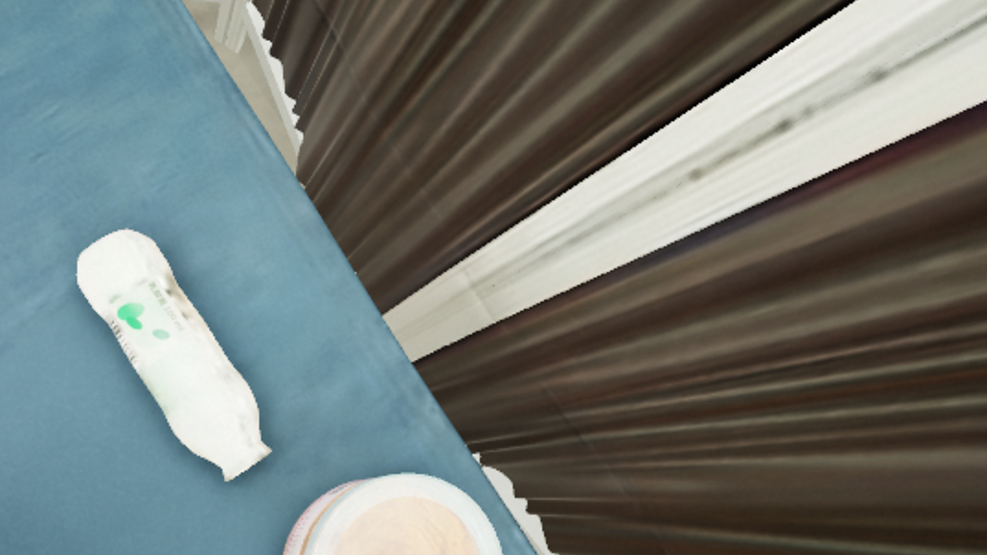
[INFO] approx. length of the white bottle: 5 inches
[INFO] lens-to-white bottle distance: 14 inches
